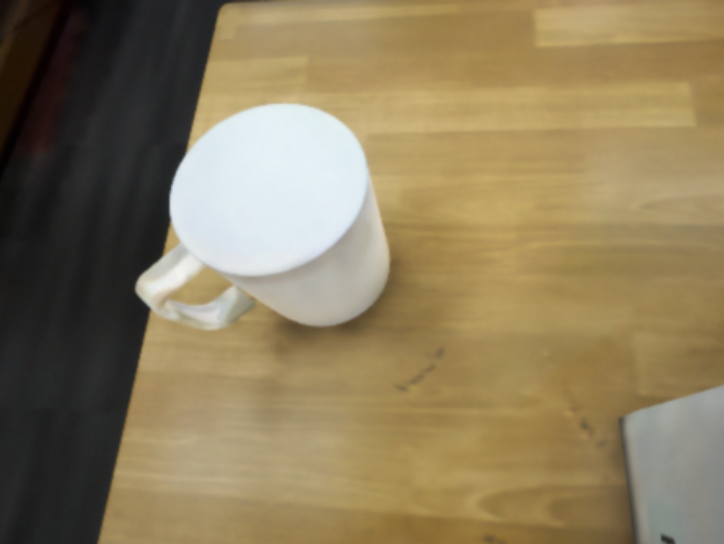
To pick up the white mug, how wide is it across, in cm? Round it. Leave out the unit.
7
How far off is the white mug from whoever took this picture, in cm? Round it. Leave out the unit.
19
